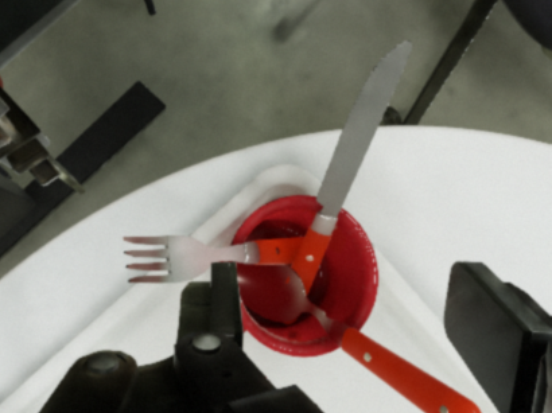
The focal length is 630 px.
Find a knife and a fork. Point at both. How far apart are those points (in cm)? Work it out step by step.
Knife: at (373, 88), depth ≈ 31.2 cm
Fork: at (189, 257), depth ≈ 32.6 cm
Gap in the image plane ≈ 12.5 cm
Depth gap = 32.6 - 31.2 = 1.4 cm
Straight-line distance = sqrt(gap in the image plane^2 + depth gap^2) = sqrt(12.5^2 + 1.4^2) = 12.6 cm
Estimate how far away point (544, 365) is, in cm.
11.9
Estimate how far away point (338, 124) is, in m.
1.219
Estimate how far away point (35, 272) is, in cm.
42.7
